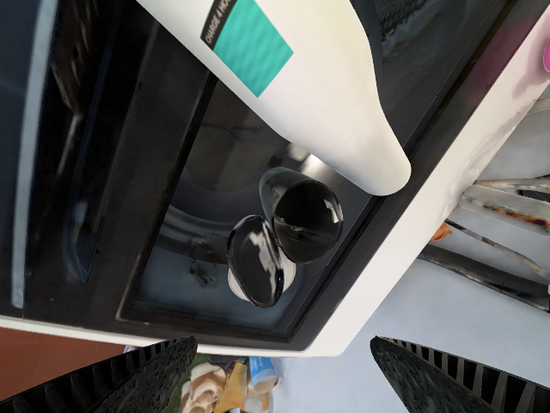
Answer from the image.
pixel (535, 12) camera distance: 0.179 m
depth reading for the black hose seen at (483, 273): 0.310 m
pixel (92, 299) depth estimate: 0.171 m
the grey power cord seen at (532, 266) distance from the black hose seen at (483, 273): 0.085 m
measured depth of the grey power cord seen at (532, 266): 0.236 m
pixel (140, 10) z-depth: 0.133 m
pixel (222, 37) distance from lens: 0.081 m
